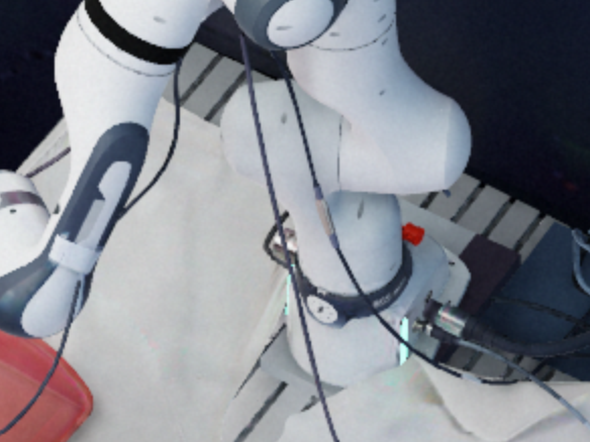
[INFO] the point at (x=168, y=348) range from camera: 4.54 meters
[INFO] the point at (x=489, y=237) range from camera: 4.63 meters
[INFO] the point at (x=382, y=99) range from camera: 4.16 meters
